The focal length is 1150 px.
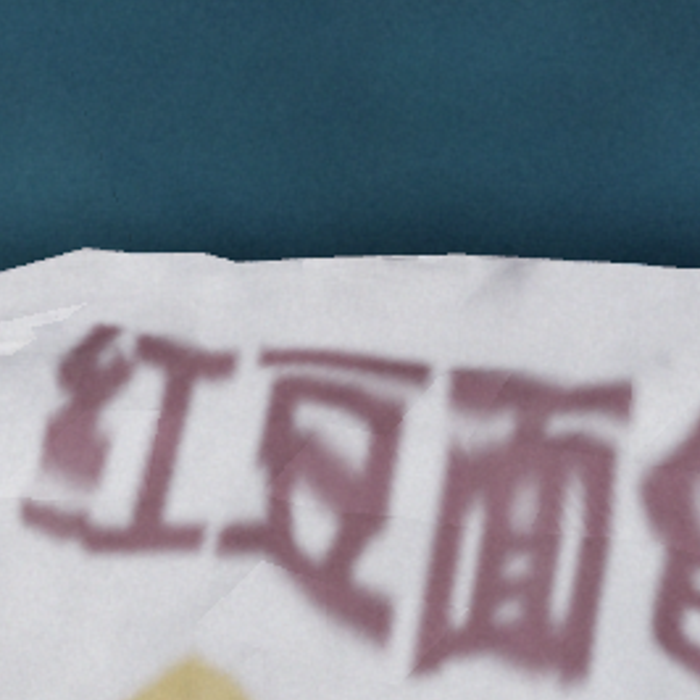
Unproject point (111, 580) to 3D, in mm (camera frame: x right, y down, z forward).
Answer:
(-14, 13, 65)

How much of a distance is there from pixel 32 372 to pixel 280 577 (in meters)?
0.019

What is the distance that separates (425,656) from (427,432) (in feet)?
0.041

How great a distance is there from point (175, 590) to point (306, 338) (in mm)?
16

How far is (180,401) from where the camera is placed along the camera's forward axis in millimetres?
68

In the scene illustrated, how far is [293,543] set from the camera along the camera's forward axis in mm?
66

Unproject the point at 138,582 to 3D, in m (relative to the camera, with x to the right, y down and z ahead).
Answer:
(-0.012, 0.013, 0.066)

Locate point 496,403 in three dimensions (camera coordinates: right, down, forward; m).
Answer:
(0.008, 0.003, 0.068)

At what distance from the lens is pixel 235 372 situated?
0.068 metres

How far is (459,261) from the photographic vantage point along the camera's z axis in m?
0.067

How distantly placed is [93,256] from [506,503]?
0.027 m

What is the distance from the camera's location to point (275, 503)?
0.067 metres

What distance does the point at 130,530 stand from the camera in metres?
0.065

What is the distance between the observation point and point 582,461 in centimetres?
6.8

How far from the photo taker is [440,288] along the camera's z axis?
0.220 feet

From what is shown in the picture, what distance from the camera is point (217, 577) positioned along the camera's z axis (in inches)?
2.62
